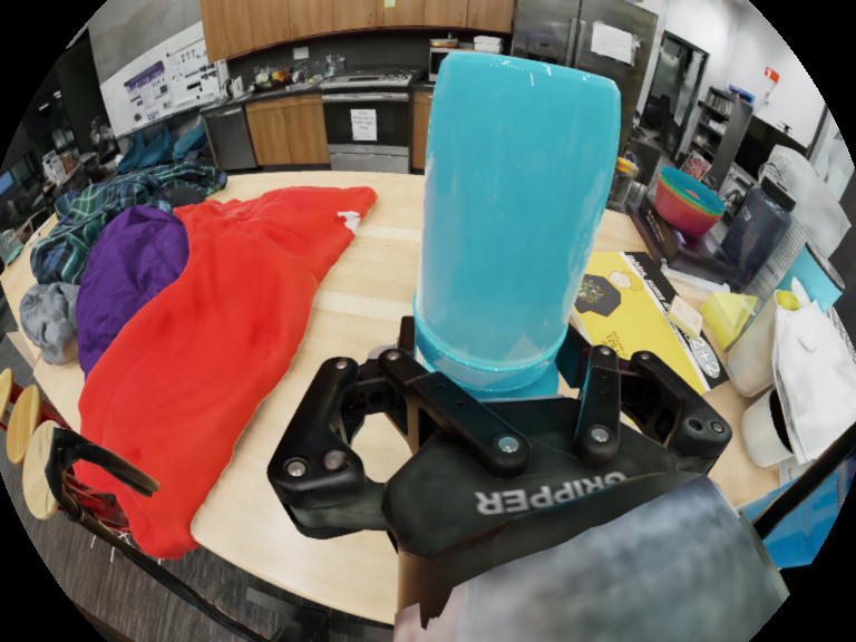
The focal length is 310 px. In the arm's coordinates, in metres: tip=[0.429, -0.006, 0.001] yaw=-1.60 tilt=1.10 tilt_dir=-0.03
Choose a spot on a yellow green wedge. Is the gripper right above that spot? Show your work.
Yellow green wedge: pixel (722, 314)
Spot straight below the gripper: (465, 389)
Gap right in the picture ≈ 0.369 m
Gap up in the picture ≈ 0.079 m
Picture right, in the arm's axes = (cos(yaw), sin(yaw)) = (cos(-1.60), sin(-1.60)) = (-0.029, -1.000)
Picture up, in the arm's axes = (-sin(yaw), cos(yaw)) = (1.000, -0.029)
Move = gap right × picture right + gap up × picture up = 0.369 × (-0.029, -1.000) + 0.079 × (1.000, -0.029) = (0.068, -0.371) m
Goal = tip + move = (0.429, -0.006) + (0.068, -0.371) = (0.497, -0.377) m
Distance to move = √(0.068² + (-0.371)²) = 0.377 m
Lined up (within 0.02 m)? 0.377 ≥ 0.02, so no
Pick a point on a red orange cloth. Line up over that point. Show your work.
Red orange cloth: pixel (279, 250)
Spot straight below the gripper: (465, 389)
Gap right in the picture ≈ -0.193 m
Gap up in the picture ≈ 0.160 m
Picture right, in the arm's axes = (cos(yaw), sin(yaw)) = (cos(-1.60), sin(-1.60)) = (-0.029, -1.000)
Picture up, in the arm's axes = (-sin(yaw), cos(yaw)) = (1.000, -0.029)
Move = gap right × picture right + gap up × picture up = -0.193 × (-0.029, -1.000) + 0.160 × (1.000, -0.029) = (0.166, 0.188) m
Goal = tip + move = (0.429, -0.006) + (0.166, 0.188) = (0.595, 0.182) m
Distance to move = √(0.166² + 0.188²) = 0.251 m
Lined up before the move (within 0.02 m)? 0.251 ≥ 0.02, so no
